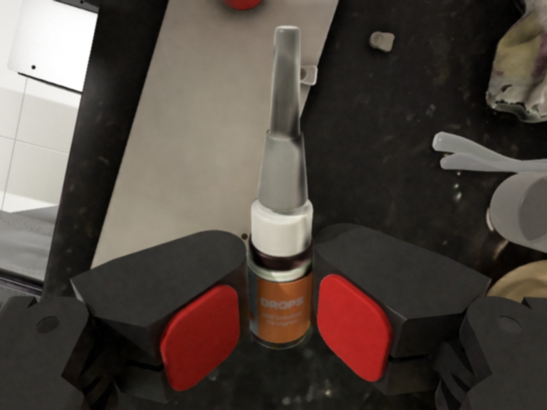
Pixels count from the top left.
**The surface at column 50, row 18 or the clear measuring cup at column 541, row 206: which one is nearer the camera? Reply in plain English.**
Out of the surface at column 50, row 18 and the clear measuring cup at column 541, row 206, closest to the camera is the clear measuring cup at column 541, row 206.

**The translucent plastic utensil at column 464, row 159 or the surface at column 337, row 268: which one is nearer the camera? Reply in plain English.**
Out of the translucent plastic utensil at column 464, row 159 and the surface at column 337, row 268, closest to the camera is the surface at column 337, row 268.

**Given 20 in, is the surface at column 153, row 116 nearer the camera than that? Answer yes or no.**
yes

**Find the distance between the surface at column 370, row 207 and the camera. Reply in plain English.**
The distance between the lens and the surface at column 370, row 207 is 10.7 in.

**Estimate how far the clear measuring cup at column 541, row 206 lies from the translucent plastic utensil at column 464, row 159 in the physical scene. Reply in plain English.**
In the real scene, the translucent plastic utensil at column 464, row 159 and the clear measuring cup at column 541, row 206 are separated by 1.9 in, point to point.

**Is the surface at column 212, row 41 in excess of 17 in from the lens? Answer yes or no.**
no

